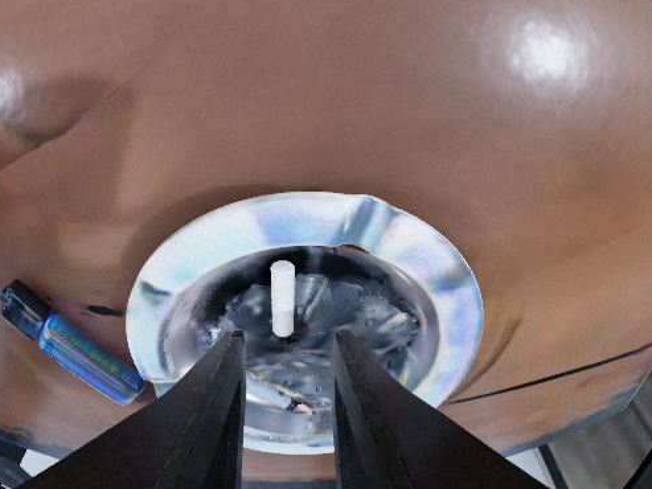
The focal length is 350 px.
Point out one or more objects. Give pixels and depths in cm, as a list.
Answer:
- blue lighter [62,350]: 10.8 cm
- white cigarette butt [286,320]: 10.2 cm

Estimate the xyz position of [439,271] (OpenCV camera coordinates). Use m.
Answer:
(0.031, 0.007, 0.091)

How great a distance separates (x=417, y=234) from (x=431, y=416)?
4.7 centimetres

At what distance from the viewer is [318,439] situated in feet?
0.423

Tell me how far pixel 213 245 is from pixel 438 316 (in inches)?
2.74

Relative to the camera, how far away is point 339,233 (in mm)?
83

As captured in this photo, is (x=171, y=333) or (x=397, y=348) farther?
(x=397, y=348)

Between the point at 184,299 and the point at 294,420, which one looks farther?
the point at 294,420

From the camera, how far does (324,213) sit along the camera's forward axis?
0.264 feet

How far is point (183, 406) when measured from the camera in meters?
0.053

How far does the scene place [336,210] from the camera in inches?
3.17

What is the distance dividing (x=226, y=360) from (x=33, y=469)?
1121 mm

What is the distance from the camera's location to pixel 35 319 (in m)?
0.100

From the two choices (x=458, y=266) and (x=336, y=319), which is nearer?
(x=458, y=266)

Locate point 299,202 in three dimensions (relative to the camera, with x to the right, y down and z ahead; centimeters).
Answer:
(-0.6, -1.0, 7.9)

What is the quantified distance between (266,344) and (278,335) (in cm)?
1.2

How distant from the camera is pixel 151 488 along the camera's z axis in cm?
3.3

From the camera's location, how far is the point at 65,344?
0.106 m
